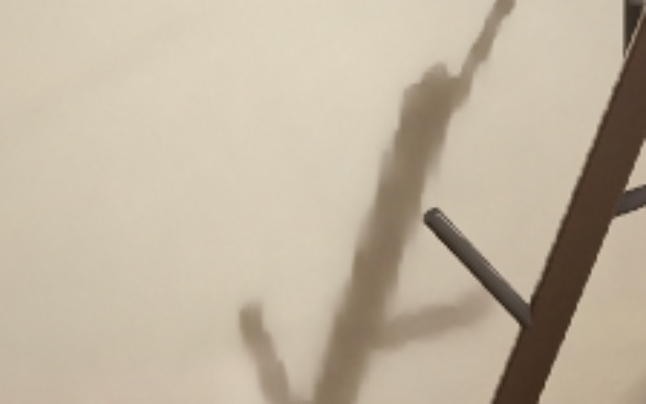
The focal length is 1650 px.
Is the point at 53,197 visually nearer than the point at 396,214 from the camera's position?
Yes

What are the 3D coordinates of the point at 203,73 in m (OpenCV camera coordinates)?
(-0.116, -0.124, 1.593)

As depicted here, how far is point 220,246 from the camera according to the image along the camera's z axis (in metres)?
1.737

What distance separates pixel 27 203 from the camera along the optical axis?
1553 millimetres

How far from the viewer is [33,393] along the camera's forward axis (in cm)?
169.4

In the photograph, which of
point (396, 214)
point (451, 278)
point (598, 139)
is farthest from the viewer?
point (451, 278)

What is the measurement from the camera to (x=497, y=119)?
1887mm

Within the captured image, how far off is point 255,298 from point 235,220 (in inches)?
4.82

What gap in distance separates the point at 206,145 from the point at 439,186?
0.352 m

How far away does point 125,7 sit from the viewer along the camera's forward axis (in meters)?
1.496

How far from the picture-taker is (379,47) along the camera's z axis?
5.622ft

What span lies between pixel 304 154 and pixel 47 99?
0.333m

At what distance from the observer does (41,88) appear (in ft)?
4.888

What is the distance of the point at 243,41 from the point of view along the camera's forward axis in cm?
160.1

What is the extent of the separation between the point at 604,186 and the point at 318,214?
0.370 m

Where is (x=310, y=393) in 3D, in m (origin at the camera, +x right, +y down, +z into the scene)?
(-0.016, 0.228, 1.961)
